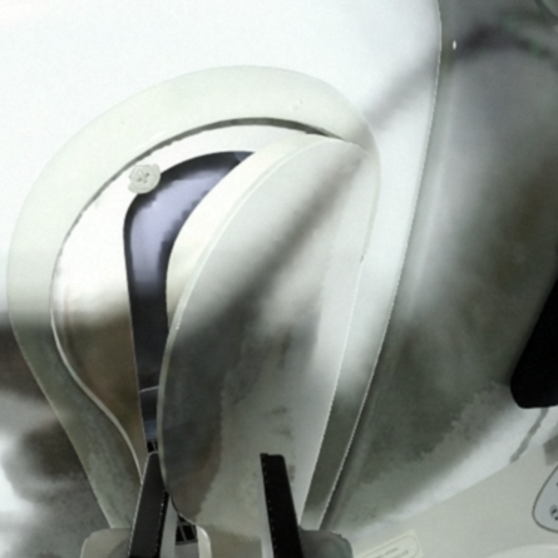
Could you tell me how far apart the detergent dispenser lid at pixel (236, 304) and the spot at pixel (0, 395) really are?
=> 10.9 centimeters.
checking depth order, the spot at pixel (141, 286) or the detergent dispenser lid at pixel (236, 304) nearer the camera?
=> The detergent dispenser lid at pixel (236, 304).
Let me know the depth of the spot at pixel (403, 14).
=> 14.4 centimeters.
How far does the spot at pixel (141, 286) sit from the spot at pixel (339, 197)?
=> 12.8 centimeters.
